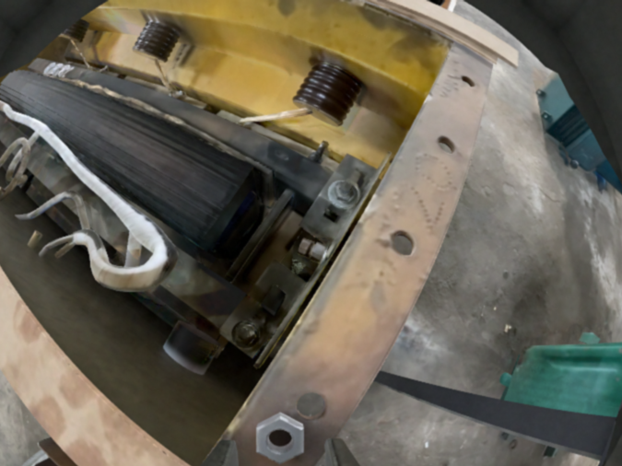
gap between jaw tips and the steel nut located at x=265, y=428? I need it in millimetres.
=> 14 millimetres
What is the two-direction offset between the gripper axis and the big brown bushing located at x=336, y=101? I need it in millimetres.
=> Right: 62 millimetres; up: 172 millimetres
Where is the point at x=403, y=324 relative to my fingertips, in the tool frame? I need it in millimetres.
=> Right: 50 millimetres; up: 26 millimetres; forward: 40 millimetres
